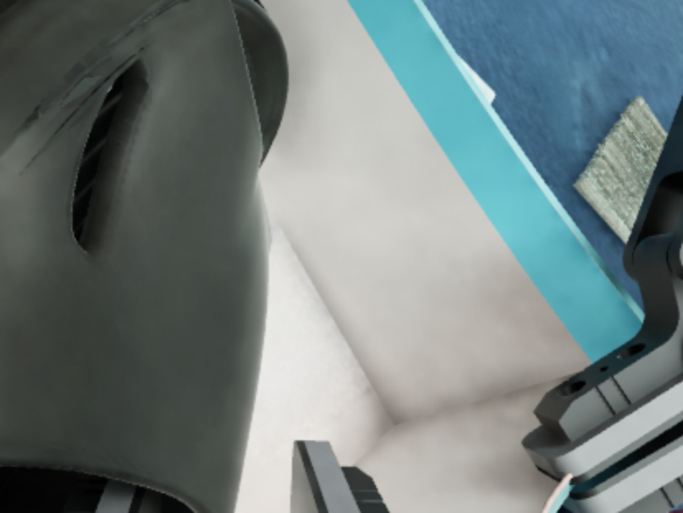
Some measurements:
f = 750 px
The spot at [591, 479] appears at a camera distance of 17.3 centimetres.
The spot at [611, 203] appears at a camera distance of 42.5 centimetres.
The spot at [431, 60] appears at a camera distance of 20.6 centimetres.
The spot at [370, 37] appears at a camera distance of 21.5 centimetres.
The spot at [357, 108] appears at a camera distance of 22.9 centimetres.
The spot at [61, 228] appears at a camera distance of 11.7 centimetres.
